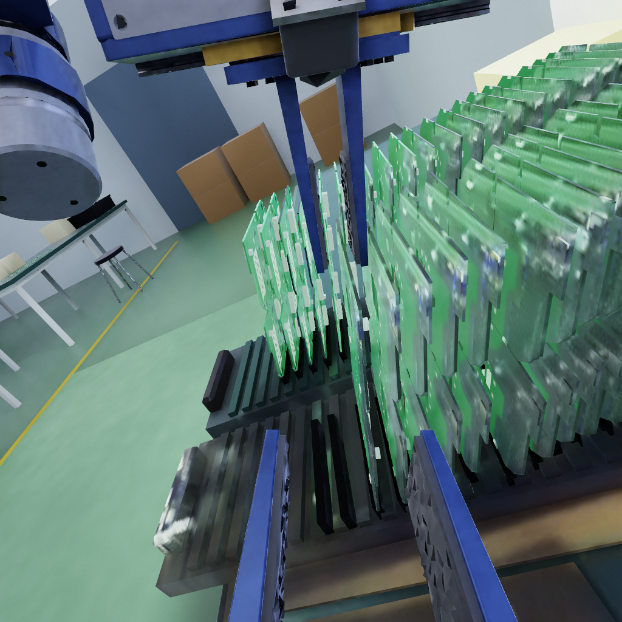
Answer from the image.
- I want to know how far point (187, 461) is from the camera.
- 36.1 centimetres.
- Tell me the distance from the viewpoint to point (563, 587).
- 20.7 centimetres.
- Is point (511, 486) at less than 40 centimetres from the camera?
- Yes.
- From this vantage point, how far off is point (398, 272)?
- 20.8 centimetres.
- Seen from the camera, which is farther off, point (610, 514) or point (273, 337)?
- Point (273, 337).
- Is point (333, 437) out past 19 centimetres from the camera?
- Yes.
